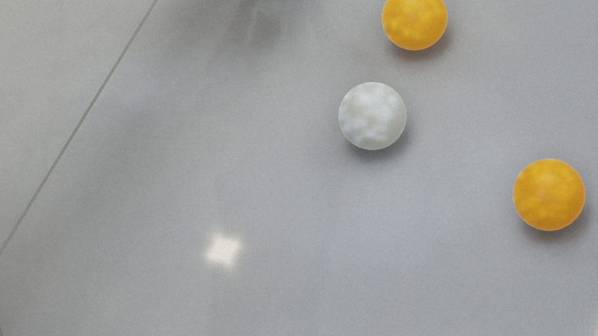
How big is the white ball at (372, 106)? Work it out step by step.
Real size ≈ 4.0 cm
Edges: (372, 82), (372, 150)
Size in pixels = 150 − 82 = 68 px
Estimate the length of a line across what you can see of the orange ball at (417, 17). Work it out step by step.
Real size ≈ 4.1 cm
Edges: (381, 17), (447, 17)
Size in pixels = 447 − 381 = 66 px
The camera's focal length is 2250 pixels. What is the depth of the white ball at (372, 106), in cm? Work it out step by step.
Distance = focal length × real size / size in pixels = 2250 × 4.0 / 68 = 132.4 cm
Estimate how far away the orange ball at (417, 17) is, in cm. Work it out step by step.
Distance = focal length × real size / size in pixels = 2250 × 4.1 / 66 = 139.8 cm
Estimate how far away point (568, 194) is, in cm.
124.6
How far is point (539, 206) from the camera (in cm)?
124.7
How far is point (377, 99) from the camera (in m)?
1.32
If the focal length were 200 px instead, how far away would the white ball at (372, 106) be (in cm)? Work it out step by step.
Distance = focal length × real size / size in pixels = 200 × 4.0 / 68 = 11.8 cm
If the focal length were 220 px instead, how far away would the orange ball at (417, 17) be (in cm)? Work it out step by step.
Distance = focal length × real size / size in pixels = 220 × 4.1 / 66 = 13.7 cm
